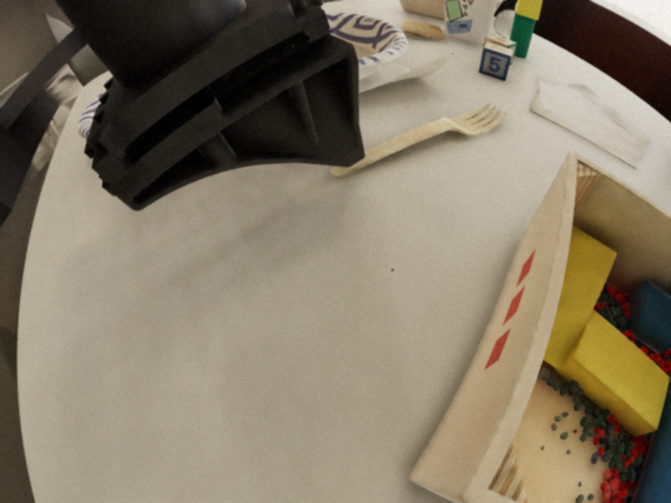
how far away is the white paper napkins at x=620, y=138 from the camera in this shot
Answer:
The camera is 0.216 meters from the white paper napkins at x=620, y=138.
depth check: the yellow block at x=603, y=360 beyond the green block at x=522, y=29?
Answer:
Nope.
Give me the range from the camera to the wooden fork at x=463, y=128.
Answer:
Depth: 0.211 meters.
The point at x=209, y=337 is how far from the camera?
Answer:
About 0.133 meters.
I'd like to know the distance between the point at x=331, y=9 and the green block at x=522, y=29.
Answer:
The distance is about 0.329 meters.
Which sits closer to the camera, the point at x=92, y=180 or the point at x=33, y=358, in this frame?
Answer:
Going with the point at x=33, y=358.
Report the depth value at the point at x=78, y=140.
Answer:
That's 0.256 meters.
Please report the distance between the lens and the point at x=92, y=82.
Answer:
The camera is 0.375 meters from the point at x=92, y=82.
